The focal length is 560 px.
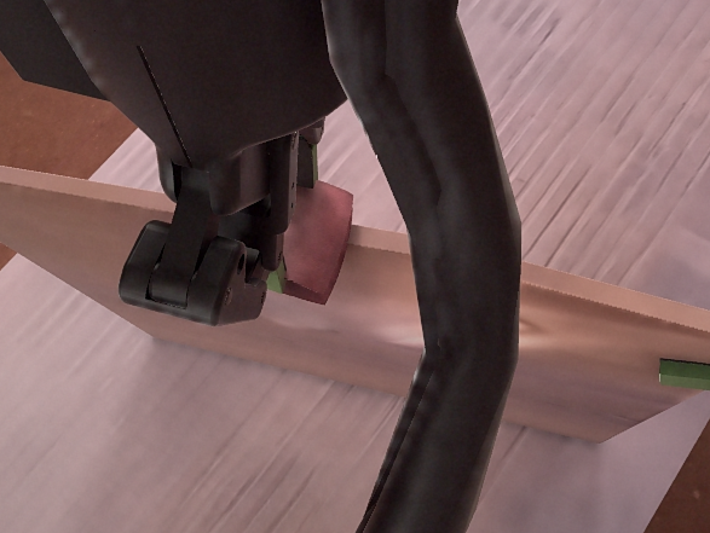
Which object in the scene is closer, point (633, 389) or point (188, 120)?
point (188, 120)

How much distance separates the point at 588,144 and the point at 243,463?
0.518m

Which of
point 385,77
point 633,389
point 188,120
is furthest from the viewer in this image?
point 633,389

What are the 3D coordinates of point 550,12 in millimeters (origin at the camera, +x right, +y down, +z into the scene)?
(254, -330, 728)

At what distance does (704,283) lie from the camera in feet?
1.844

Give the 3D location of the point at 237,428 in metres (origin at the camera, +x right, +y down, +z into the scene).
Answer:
(-0.123, 0.170, 0.584)

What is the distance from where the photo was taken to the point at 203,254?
0.477 ft

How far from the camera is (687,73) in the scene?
660 mm

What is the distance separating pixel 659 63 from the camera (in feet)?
2.200

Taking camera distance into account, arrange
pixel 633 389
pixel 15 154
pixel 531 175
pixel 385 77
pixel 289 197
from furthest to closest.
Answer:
pixel 15 154
pixel 531 175
pixel 633 389
pixel 289 197
pixel 385 77

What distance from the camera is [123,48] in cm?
9.8

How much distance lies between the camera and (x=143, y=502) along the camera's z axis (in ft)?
1.870

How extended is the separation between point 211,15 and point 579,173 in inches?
24.12

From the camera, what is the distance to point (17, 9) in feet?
0.381

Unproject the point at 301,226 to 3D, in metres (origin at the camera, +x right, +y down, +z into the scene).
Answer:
(-0.023, -0.018, 0.245)

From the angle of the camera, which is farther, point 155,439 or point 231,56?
point 155,439

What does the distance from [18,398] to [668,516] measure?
2.744 feet

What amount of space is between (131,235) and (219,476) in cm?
33.6

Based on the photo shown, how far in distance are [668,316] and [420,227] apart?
0.187 meters

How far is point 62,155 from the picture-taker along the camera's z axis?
121.5 cm

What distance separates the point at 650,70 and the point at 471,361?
0.704 m

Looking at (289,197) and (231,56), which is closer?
(231,56)

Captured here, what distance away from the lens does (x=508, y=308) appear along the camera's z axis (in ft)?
0.335
